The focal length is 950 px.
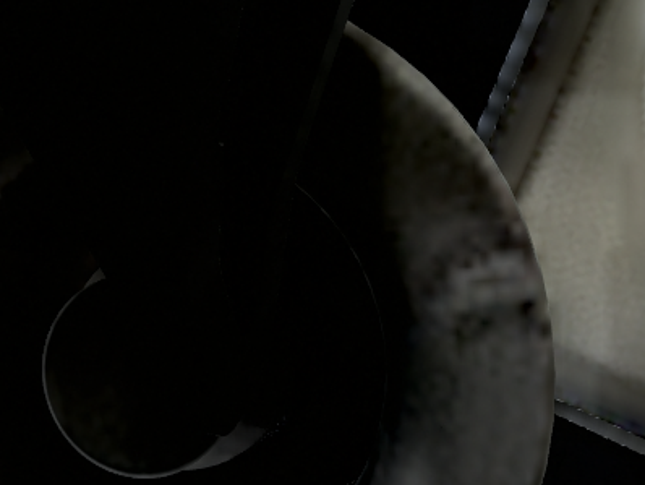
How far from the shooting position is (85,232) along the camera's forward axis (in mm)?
100

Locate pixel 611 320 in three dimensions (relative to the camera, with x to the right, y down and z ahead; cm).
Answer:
(7.3, 2.0, 23.9)

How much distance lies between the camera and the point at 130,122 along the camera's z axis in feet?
0.272

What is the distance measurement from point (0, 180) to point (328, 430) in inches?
2.86

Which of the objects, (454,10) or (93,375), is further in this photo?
(454,10)

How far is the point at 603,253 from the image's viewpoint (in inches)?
9.37

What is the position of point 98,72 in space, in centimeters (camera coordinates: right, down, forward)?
(-1.9, -1.4, 7.9)

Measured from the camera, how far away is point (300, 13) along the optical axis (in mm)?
125

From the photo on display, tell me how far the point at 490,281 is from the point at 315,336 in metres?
0.043

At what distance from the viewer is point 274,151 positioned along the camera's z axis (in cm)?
12.9

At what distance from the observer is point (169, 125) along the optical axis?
8.3 cm

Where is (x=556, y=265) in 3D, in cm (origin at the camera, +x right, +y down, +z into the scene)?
(5.9, 0.6, 24.1)

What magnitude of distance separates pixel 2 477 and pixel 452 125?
99 millimetres

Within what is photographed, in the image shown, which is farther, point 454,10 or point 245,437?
point 454,10

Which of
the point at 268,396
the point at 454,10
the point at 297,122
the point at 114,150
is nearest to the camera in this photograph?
the point at 114,150

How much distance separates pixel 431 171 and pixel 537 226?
111 mm

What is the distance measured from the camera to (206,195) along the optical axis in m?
0.100

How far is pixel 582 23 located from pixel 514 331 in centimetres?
12.3

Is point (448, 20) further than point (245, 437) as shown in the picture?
Yes

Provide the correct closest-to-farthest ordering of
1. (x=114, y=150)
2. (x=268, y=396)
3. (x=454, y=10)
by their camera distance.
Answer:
1. (x=114, y=150)
2. (x=268, y=396)
3. (x=454, y=10)

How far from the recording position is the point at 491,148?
0.795 ft

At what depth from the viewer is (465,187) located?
0.449 feet

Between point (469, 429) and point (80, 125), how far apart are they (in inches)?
3.16
